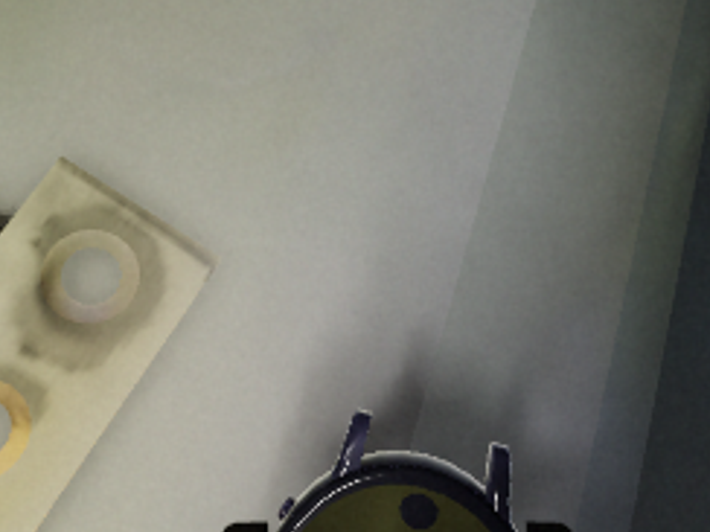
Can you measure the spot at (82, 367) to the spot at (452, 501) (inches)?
4in
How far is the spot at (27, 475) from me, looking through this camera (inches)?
6in
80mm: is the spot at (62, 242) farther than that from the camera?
yep
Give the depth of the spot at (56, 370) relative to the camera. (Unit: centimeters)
14cm
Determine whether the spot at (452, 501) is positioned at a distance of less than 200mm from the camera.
yep
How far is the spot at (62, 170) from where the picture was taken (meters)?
0.14m
